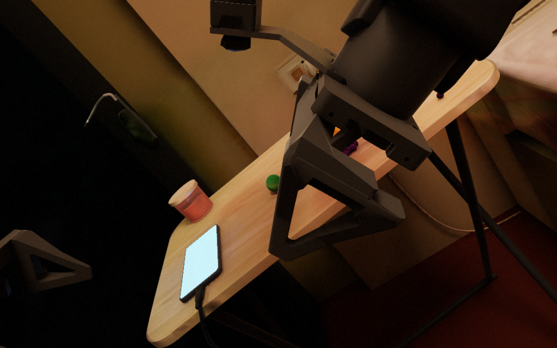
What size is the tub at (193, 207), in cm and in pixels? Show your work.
Actual size ≈ 6.1 cm
Opposite edges: (184, 216), (206, 195)
Size in the image = √((206 − 184)² + (216 − 195)²) = 30 px
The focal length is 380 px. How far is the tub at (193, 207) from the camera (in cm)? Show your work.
Distance = focal length × actual size / size in the image = 380 × 6.1 / 30 = 77.3 cm
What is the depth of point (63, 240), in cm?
101.8
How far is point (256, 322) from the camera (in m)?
1.14
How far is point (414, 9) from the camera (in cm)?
17.4
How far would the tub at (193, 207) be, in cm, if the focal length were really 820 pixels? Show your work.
Distance = focal length × actual size / size in the image = 820 × 6.1 / 30 = 166.7 cm
